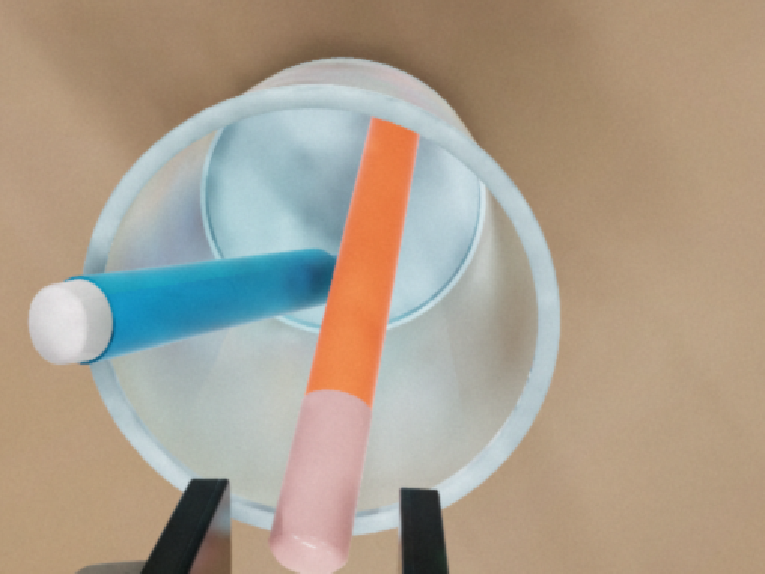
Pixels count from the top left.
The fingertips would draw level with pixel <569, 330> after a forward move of 4 in.
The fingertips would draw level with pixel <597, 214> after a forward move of 4 in.
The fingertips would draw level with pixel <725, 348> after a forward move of 4 in.
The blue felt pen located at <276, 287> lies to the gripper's left.
